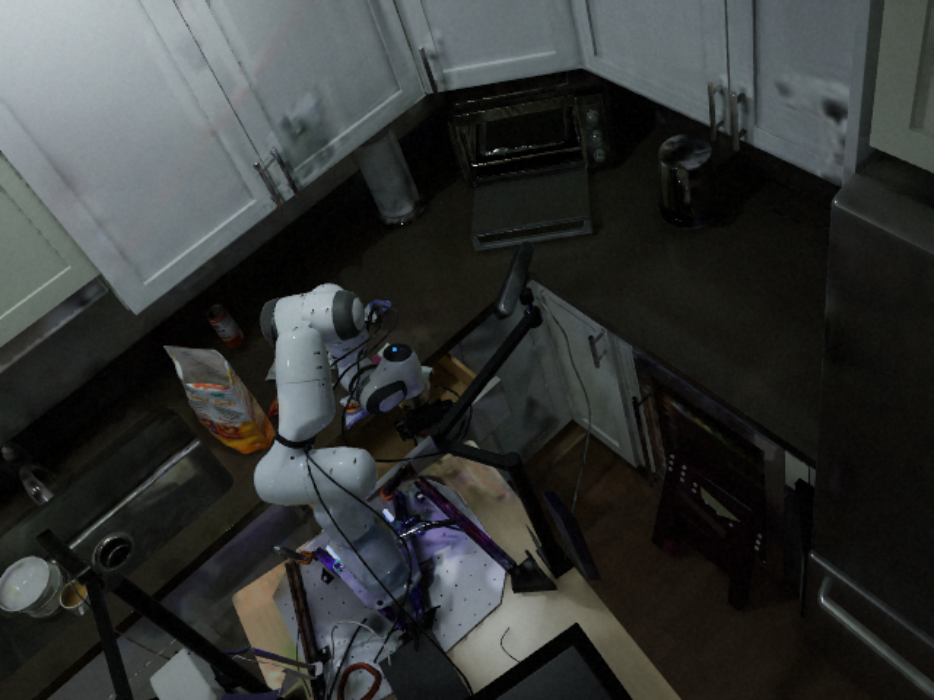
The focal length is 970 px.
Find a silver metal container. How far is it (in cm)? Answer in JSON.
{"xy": [691, 177], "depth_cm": 244.2}
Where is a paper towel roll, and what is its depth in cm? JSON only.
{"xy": [386, 159], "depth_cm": 268.5}
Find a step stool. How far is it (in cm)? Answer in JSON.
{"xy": [704, 500], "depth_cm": 270.2}
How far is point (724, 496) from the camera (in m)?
2.61
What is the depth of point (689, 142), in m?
2.48
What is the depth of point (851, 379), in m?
1.65
